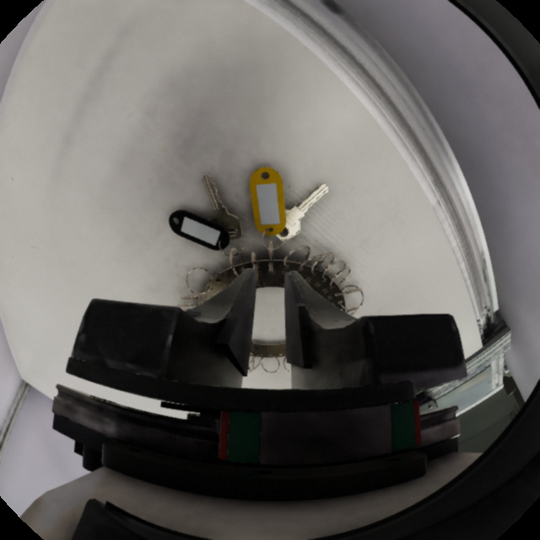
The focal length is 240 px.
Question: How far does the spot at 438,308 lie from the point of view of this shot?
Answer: roughly 232 mm

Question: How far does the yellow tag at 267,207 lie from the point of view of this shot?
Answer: roughly 161 mm

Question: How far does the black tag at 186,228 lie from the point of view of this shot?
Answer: roughly 171 mm

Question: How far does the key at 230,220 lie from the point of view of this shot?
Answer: roughly 167 mm

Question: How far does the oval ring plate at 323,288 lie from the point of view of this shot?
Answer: roughly 198 mm

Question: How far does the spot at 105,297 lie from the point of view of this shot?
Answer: roughly 219 mm

